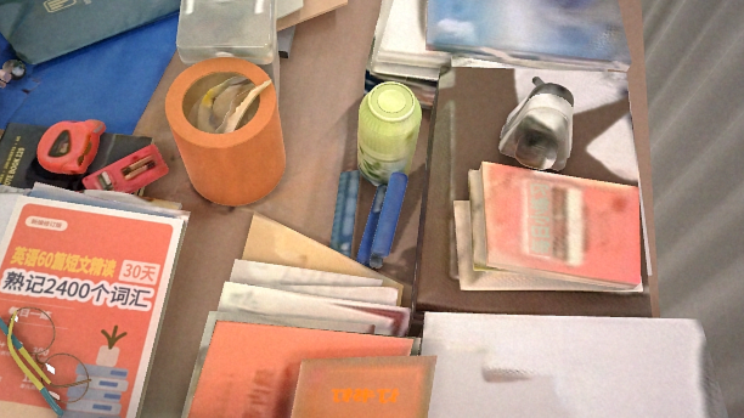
> Need the small red books at pixel <536, 227>'s length.
(A) 4.9 cm
(B) 17.1 cm
(C) 9.2 cm
(B)
> Q: distance between the dark teal pouch at pixel <62, 15> and the blue book at pixel <513, 34>?
(A) 70.7 cm
(B) 140.8 cm
(C) 280.4 cm
(A)
> Which of the blue book at pixel <513, 34> and the small red books at pixel <536, 227> is at the front, depth-wise?
(A) the small red books
(B) the blue book
(A)
> Find the distance between the dark teal pouch at pixel <62, 15> and the camera.
(A) 51.4 cm
(B) 453.1 cm
(C) 219.4 cm
(D) 106.2 cm
(D)
